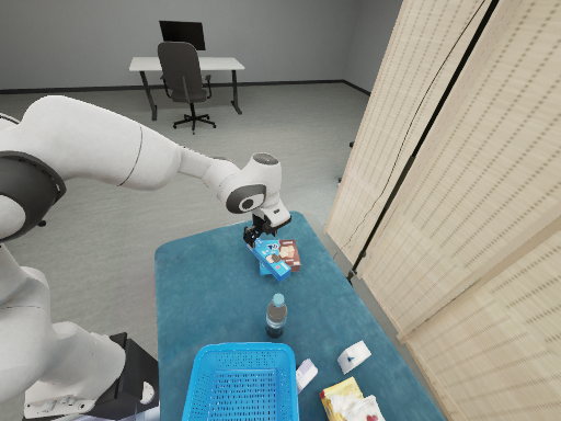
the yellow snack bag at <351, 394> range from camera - 560 millimeters.
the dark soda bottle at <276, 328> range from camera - 664 millimeters.
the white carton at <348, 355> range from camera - 624 millimeters.
